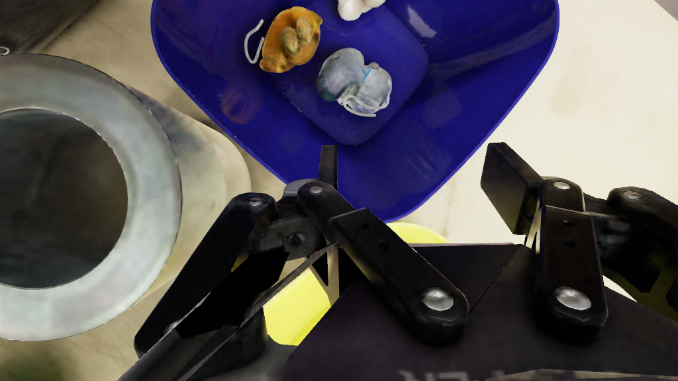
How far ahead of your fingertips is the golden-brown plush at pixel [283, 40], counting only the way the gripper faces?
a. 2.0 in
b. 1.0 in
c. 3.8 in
c
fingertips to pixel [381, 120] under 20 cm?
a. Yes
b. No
a
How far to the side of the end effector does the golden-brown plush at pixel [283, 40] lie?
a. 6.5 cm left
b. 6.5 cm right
a
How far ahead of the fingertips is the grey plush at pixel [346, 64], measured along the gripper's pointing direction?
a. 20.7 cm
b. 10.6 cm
b
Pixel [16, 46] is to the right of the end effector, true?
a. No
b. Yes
a
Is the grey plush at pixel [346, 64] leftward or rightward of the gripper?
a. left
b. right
a
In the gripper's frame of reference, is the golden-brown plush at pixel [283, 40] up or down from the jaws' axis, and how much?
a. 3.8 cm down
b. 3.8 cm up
b
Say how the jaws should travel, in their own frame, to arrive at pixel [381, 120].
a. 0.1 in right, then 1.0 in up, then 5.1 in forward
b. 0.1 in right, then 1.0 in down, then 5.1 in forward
b
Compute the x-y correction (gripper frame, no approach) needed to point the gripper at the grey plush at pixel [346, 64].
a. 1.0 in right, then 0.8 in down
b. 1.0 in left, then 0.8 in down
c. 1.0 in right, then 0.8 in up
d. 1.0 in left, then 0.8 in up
d
